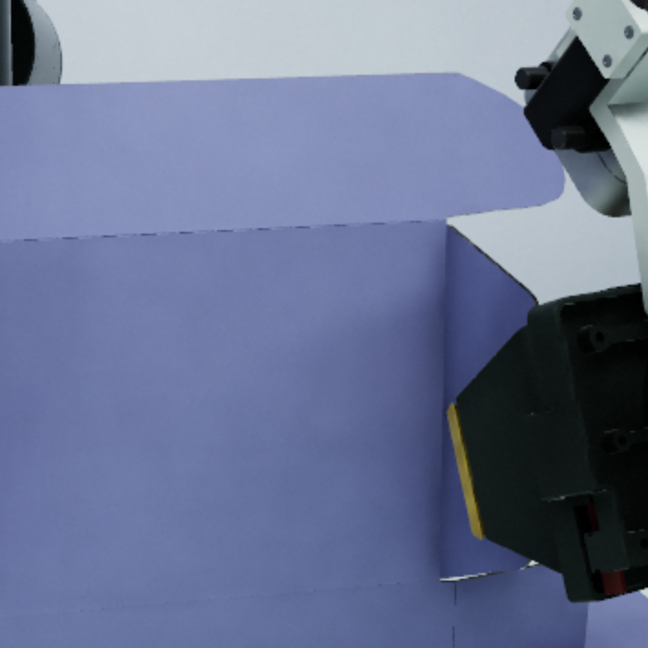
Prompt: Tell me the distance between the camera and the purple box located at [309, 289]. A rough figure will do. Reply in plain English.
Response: Seen from the camera, the purple box located at [309, 289] lies at a depth of 51 centimetres.

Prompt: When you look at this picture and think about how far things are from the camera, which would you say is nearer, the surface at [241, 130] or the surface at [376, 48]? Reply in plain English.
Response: Depth-wise, of the surface at [241, 130] and the surface at [376, 48], the nearer is the surface at [241, 130].

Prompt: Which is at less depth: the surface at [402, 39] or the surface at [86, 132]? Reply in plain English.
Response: Of the surface at [402, 39] and the surface at [86, 132], nearest the camera position is the surface at [86, 132].

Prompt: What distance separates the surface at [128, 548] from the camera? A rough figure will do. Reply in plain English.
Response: Seen from the camera, the surface at [128, 548] lies at a depth of 52 centimetres.

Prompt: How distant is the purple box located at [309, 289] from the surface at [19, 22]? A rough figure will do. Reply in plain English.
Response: The straight-line distance between the surface at [19, 22] and the purple box located at [309, 289] is 16 centimetres.

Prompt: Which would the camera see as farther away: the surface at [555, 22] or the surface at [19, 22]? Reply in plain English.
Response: Of the surface at [555, 22] and the surface at [19, 22], the more remote from the camera is the surface at [555, 22].

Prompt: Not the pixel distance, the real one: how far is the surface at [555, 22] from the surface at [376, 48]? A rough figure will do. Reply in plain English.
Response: The real-world distance between the surface at [555, 22] and the surface at [376, 48] is approximately 11 centimetres.

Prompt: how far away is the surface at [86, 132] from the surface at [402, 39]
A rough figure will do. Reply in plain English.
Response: The actual distance between the surface at [402, 39] and the surface at [86, 132] is close to 59 centimetres.

